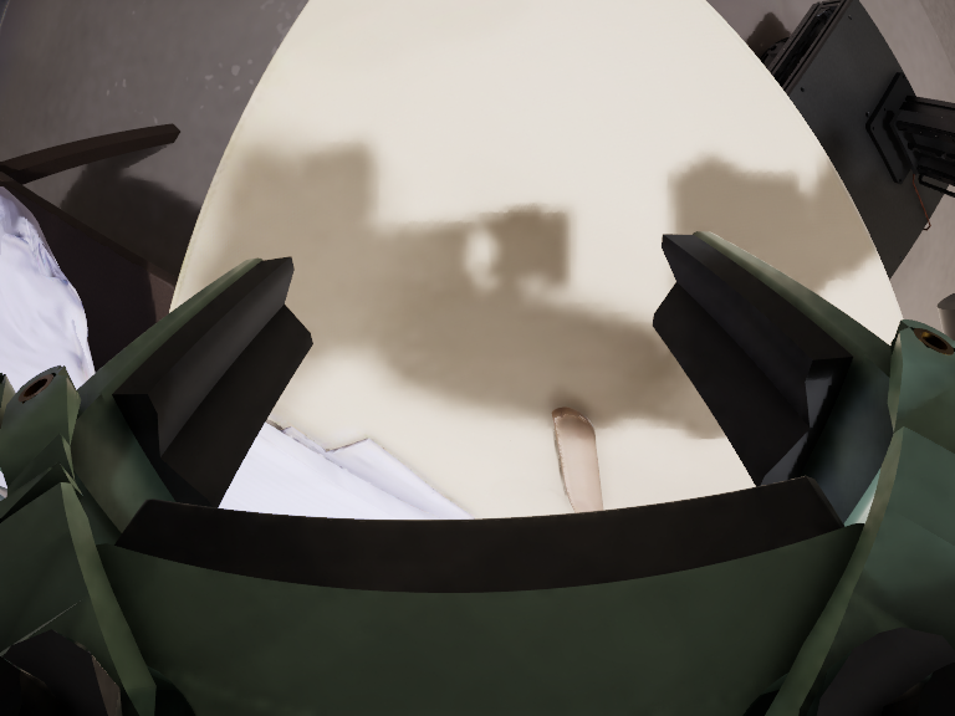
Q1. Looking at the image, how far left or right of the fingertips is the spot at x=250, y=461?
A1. 5.5 inches to the left

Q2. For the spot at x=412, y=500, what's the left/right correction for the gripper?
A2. 1.7 inches to the left

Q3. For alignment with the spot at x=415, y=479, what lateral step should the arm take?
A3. 1.5 inches to the left

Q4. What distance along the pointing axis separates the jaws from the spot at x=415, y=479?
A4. 3.2 inches

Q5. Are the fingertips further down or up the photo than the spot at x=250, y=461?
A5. up

